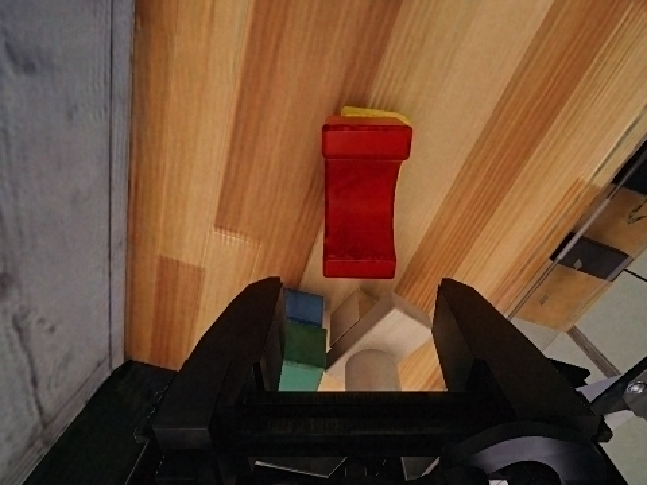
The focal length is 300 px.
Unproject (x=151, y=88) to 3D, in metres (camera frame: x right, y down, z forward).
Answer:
(-0.082, -0.073, 0.148)

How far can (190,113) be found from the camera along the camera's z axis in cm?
15.2

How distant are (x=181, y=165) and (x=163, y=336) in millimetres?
131

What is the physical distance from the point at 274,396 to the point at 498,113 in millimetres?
156

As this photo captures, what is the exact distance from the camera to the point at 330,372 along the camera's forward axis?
0.17m

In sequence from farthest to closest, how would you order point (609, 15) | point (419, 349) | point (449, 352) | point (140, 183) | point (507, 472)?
point (419, 349) > point (140, 183) > point (609, 15) > point (449, 352) > point (507, 472)

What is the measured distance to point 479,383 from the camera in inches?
2.82

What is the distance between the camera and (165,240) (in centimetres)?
18.7

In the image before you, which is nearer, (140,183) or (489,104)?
(489,104)

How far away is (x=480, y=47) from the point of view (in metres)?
0.13

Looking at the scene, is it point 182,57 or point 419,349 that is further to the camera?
point 419,349

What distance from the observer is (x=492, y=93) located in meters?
0.14

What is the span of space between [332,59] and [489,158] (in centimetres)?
9.3

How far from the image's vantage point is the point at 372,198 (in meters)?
0.13

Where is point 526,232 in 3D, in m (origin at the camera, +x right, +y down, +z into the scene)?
(0.119, -0.006, 0.172)

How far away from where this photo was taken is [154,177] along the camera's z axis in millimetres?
169
